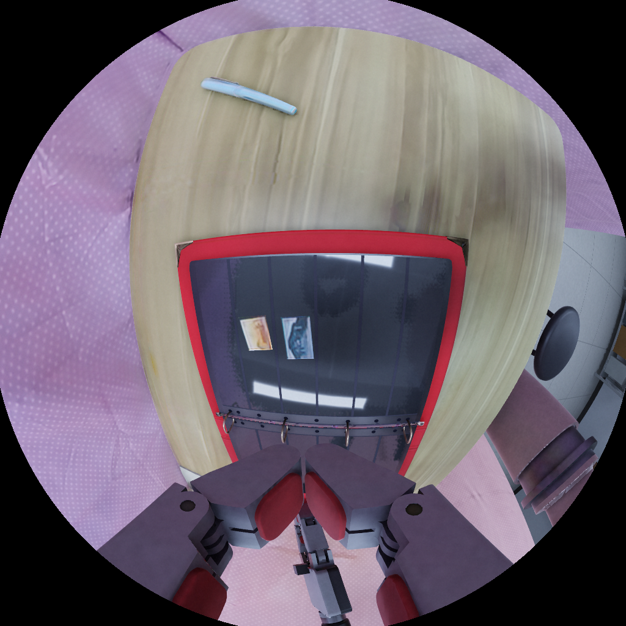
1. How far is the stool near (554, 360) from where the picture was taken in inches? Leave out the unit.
18.8
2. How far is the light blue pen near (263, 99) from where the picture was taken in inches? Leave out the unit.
5.8
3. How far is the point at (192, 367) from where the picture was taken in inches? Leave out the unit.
10.7
